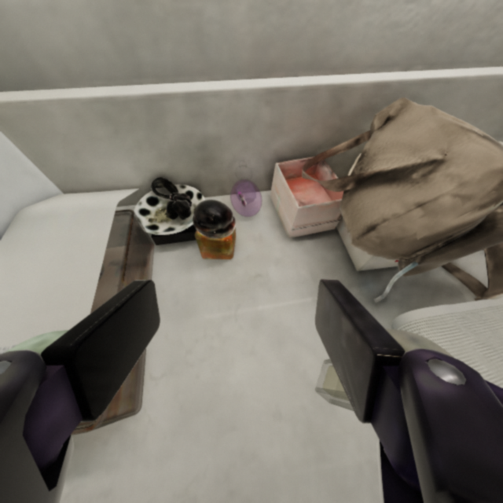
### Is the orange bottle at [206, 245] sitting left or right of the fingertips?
left

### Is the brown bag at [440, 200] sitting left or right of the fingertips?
right

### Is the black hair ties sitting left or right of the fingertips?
left

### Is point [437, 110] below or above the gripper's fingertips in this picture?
above

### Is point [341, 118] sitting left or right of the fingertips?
right

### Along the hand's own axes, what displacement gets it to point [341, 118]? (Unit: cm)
right 12.9; up 13.7; forward 23.6

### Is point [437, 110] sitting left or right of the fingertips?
right

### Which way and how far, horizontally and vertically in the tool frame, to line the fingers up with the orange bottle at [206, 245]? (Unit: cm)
left 5.1; down 2.4

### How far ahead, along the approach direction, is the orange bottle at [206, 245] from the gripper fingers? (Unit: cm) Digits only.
16.8

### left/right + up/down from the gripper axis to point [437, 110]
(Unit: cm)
right 18.8; up 11.8

